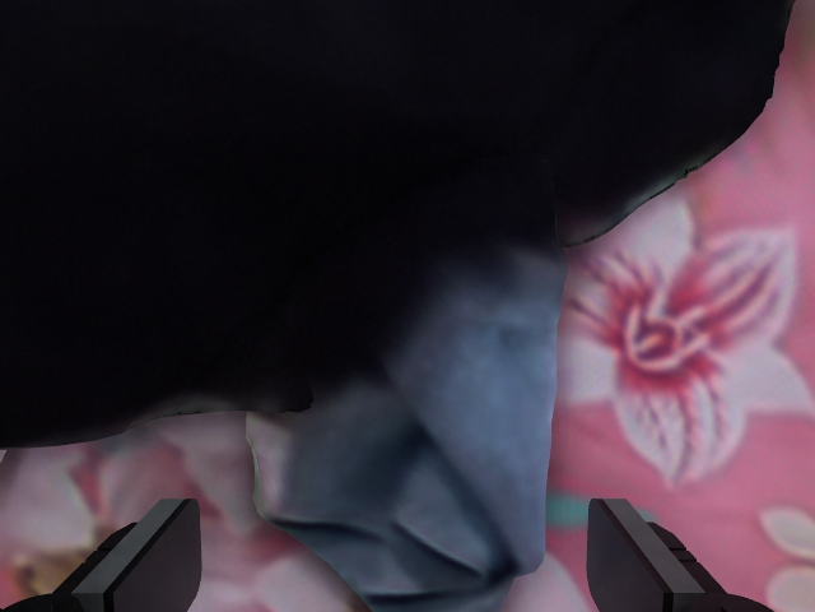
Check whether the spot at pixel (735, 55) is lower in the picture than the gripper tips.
no

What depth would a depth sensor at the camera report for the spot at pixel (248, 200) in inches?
approximately 5.3 inches

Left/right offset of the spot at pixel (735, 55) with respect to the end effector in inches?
right by 3.5 inches

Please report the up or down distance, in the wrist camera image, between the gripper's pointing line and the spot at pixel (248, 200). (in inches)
up by 2.9 inches

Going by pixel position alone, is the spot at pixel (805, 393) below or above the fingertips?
above

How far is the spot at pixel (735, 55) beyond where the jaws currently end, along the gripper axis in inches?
approximately 1.2 inches

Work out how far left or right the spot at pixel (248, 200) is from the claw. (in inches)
left by 1.3 inches

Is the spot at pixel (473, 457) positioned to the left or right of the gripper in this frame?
right

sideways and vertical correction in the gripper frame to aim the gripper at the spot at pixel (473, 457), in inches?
right by 0.7 inches / up by 0.5 inches

